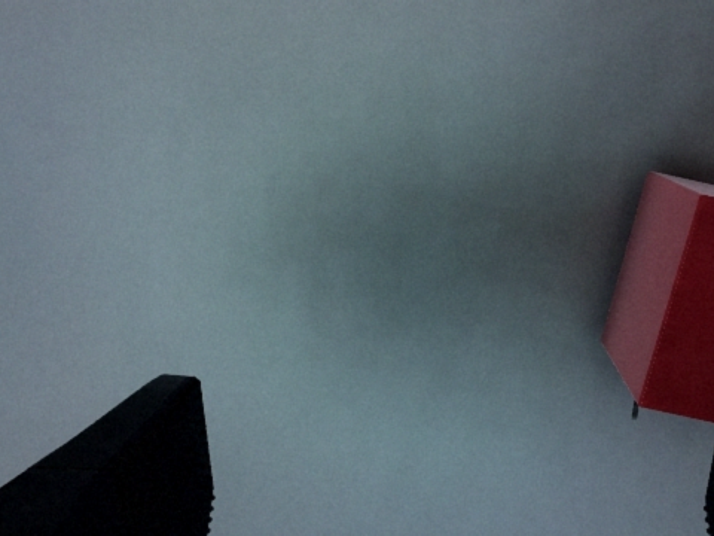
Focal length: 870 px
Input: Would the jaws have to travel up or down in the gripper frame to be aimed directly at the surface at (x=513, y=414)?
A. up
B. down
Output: B.
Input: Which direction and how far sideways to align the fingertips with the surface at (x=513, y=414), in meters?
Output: 0.014m to the right
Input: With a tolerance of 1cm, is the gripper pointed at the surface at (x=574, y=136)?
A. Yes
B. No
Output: B.
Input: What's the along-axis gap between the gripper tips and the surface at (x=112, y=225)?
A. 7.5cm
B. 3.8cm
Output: A.
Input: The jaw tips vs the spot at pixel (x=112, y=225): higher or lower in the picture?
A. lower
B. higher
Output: A.
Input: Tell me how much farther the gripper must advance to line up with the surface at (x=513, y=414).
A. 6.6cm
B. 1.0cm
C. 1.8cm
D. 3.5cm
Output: A.
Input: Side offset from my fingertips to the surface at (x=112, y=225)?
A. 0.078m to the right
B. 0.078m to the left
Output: B.
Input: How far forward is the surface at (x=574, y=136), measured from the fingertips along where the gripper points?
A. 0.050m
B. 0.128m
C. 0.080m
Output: C.
